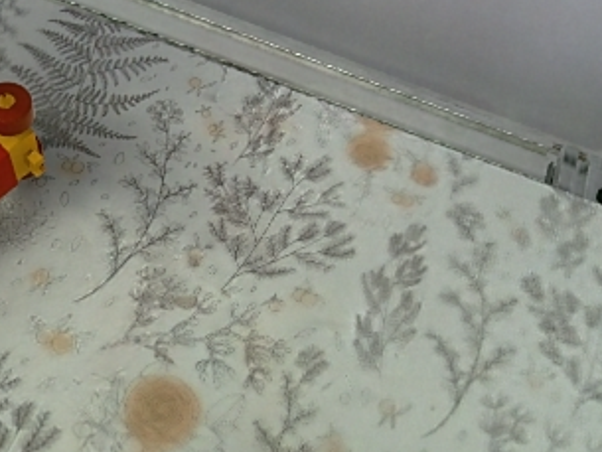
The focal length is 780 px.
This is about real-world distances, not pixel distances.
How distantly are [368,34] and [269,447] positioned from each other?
34.7cm

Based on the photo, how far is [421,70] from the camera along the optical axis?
2.068 ft

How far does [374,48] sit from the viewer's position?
627 millimetres

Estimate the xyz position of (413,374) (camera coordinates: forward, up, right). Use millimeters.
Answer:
(442, -82, 60)

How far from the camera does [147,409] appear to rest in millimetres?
396

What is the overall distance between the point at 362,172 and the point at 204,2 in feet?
0.76

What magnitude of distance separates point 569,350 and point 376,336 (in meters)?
0.11

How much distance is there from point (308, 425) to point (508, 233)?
0.19 m

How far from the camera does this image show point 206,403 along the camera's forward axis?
15.94 inches

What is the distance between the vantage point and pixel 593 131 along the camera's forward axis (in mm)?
628

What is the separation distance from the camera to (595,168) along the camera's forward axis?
580 mm

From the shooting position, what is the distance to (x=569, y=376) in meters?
0.46

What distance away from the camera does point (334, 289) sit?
46.0 cm

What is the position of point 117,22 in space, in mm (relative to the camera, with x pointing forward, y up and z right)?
(571, 152, -138)

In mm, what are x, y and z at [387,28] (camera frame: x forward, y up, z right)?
(609, 149, 63)

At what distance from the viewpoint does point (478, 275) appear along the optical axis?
48.7 cm
